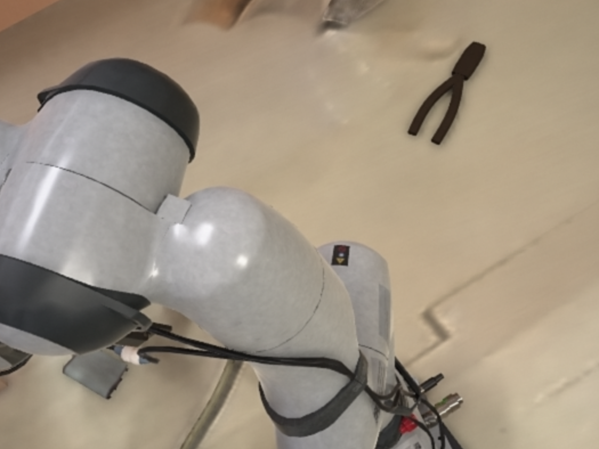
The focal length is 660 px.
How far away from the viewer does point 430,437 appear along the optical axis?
808 mm

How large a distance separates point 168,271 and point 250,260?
2.22 inches

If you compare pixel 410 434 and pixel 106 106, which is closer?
pixel 106 106

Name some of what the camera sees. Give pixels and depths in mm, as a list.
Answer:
- dark brown pliers (459, 74): 1230 mm
- olive-beige hose (218, 386): 1043 mm

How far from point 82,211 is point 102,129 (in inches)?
2.30

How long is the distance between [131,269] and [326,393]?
23.6cm

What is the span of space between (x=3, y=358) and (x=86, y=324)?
1.277 ft

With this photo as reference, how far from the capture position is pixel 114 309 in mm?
421

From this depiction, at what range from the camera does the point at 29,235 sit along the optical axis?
0.41 m

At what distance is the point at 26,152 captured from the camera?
0.45 m

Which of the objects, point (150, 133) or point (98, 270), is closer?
point (98, 270)

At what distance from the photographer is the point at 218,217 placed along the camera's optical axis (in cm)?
44.4

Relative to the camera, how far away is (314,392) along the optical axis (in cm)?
57.9

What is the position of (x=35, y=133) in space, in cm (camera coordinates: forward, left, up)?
(45.3, 17.9, 6.1)

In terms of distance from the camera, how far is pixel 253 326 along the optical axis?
47.1 centimetres

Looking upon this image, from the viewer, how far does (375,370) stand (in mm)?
642

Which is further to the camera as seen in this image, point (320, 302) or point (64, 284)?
point (320, 302)

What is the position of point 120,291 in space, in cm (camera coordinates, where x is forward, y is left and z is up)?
(42.6, 11.6, -4.3)
